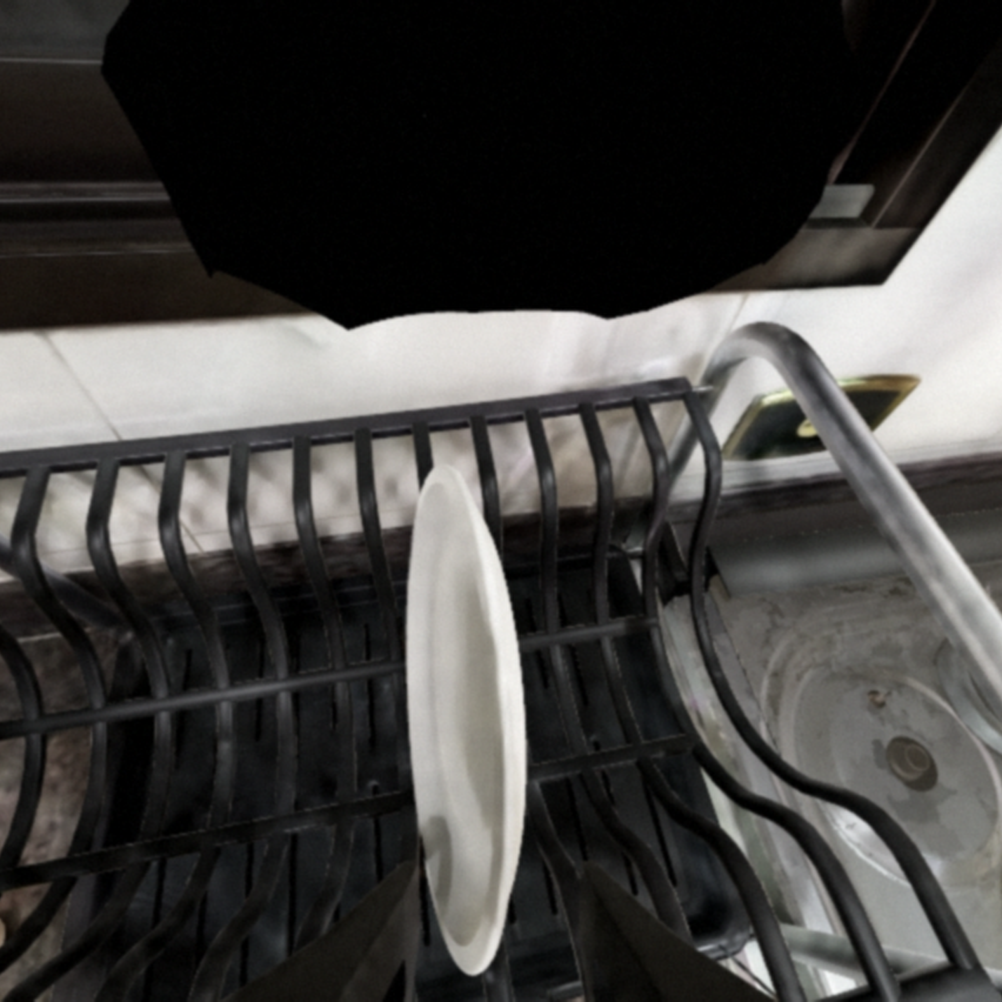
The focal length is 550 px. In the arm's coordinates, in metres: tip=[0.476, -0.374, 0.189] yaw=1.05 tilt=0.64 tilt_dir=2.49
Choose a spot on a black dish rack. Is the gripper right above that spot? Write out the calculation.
Black dish rack: at (214, 818)
Going straight down, the gripper lands at: (471, 882)
Gap right in the image ≈ -0.112 m
Gap up in the image ≈ 0.024 m
Image right, in the arm's axes = (cos(yaw), sin(yaw)) = (cos(1.05), sin(1.05)) = (0.498, 0.867)
Image up, in the arm's axes = (-sin(yaw), cos(yaw)) = (-0.867, 0.498)
Move = gap right * image right + gap up * image up = -0.112 * (0.498, 0.867) + 0.024 * (-0.867, 0.498) = (-0.077, -0.085) m
Goal = tip + move = (0.476, -0.374) + (-0.077, -0.085) = (0.399, -0.459) m
Length of the move = sqrt((-0.077)^2 + (-0.085)^2) = 0.115 m
Lined up (within 0.02 m)? 0.115 >= 0.02, so no
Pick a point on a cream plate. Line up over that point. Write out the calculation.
Cream plate: at (446, 745)
Going straight down, the gripper lands at: (471, 882)
Gap right in the image ≈ -0.010 m
Gap up in the image ≈ 0.047 m
Image right, in the arm's axes = (cos(yaw), sin(yaw)) = (cos(1.05), sin(1.05)) = (0.498, 0.867)
Image up, in the arm's axes = (-sin(yaw), cos(yaw)) = (-0.867, 0.498)
Move = gap right * image right + gap up * image up = -0.010 * (0.498, 0.867) + 0.047 * (-0.867, 0.498) = (-0.046, 0.015) m
Goal = tip + move = (0.476, -0.374) + (-0.046, 0.015) = (0.430, -0.359) m
Length of the move = sqrt((-0.046)^2 + 0.015^2) = 0.048 m
Lined up before moving (within 0.02 m)? 0.048 >= 0.02, so no
